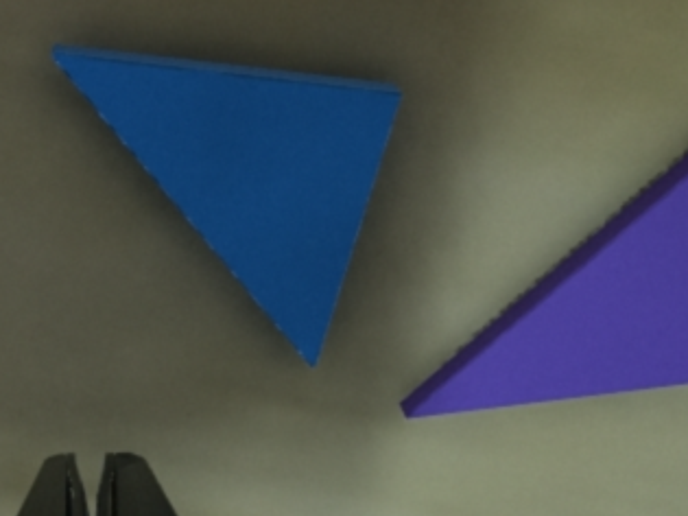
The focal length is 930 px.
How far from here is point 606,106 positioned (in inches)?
4.82

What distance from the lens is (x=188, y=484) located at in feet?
0.464

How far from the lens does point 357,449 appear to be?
0.145 meters

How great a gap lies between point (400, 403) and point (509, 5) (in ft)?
0.187

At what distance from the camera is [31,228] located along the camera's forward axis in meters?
0.112

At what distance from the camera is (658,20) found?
118 mm

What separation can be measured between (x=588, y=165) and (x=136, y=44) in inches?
2.28

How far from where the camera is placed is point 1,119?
0.104 meters

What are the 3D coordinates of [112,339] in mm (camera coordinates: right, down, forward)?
(-32, 11, 124)

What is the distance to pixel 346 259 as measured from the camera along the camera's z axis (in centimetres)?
12.1

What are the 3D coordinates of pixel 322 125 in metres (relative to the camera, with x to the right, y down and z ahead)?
(-0.003, -0.015, 0.111)

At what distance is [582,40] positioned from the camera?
117mm

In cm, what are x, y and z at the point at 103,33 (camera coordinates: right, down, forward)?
(-2.7, -2.5, 10.2)

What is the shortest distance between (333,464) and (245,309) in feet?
0.107

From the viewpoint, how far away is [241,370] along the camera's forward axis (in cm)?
13.2
